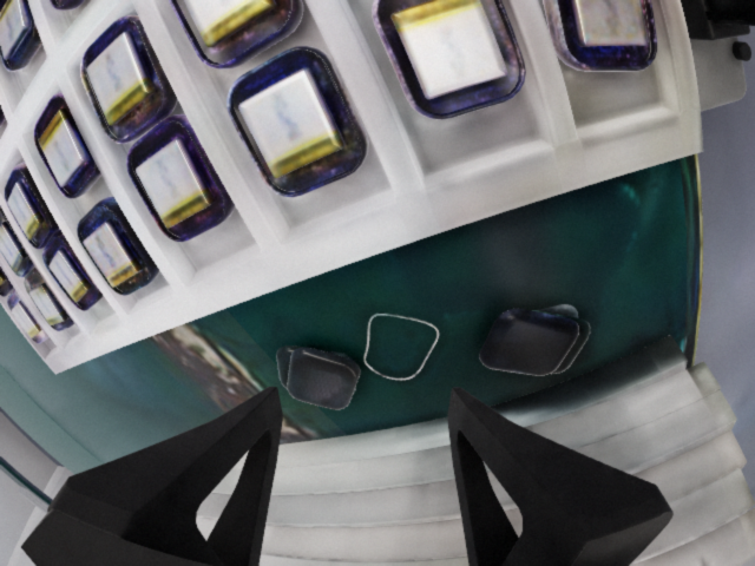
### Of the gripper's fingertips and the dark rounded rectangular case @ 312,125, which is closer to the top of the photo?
The dark rounded rectangular case @ 312,125 is nearer the top of the photo than the gripper's fingertips.

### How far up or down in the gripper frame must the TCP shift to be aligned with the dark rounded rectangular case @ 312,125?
I'd say 8.6 centimeters up.

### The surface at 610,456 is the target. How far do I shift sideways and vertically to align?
Needs 12.0 centimeters to the right and 5.3 centimeters down to point at the surface at 610,456.

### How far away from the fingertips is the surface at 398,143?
Around 8.4 centimeters, I'd say.

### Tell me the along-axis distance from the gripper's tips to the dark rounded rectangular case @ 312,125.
It's 2.3 centimeters.

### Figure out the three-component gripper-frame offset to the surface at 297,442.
Roughly 5.4 centimeters to the left, 12.1 centimeters down and 9.5 centimeters forward.

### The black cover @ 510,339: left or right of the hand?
I'm going with right.

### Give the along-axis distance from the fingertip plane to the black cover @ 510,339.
Looks like 4.5 centimeters.

